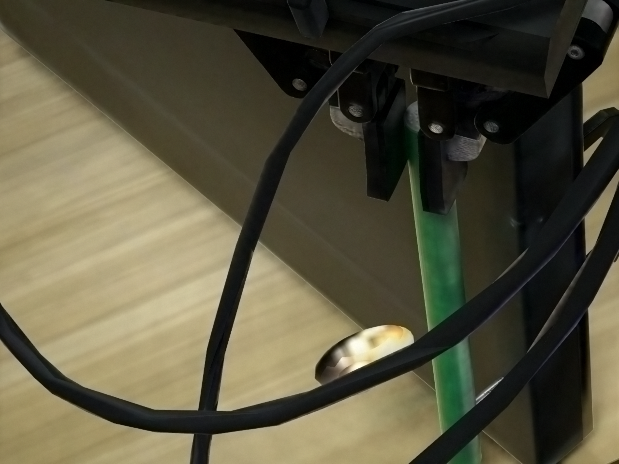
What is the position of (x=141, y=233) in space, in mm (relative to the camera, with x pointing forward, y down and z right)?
(1082, 1, -74)

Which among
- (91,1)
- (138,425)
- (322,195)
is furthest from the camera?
(91,1)

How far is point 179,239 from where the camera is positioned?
1078 mm

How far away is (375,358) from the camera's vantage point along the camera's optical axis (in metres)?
0.862

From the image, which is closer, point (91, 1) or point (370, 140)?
point (370, 140)

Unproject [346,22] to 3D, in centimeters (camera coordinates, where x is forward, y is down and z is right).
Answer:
(61.0, -5.2, 0.9)

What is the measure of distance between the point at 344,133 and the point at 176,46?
0.109 metres

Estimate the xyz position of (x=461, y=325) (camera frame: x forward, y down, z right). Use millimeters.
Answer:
(515, 20, 32)

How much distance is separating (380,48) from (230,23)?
4.2 cm

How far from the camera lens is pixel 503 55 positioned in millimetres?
598

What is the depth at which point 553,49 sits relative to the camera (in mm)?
598

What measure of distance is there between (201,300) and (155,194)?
64 mm

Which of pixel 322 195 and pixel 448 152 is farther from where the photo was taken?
pixel 322 195

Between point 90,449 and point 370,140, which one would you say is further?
point 90,449

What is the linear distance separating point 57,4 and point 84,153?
77mm

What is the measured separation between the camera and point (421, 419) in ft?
3.306

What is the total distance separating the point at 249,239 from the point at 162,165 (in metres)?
0.485

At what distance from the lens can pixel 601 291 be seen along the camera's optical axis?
1037mm

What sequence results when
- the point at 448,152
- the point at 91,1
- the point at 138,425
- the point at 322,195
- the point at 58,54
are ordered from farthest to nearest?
1. the point at 58,54
2. the point at 91,1
3. the point at 322,195
4. the point at 448,152
5. the point at 138,425

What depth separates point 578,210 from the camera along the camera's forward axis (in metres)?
0.491

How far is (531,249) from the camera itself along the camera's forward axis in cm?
49.9

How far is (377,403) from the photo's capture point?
1015 mm

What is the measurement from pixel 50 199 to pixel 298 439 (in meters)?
0.174
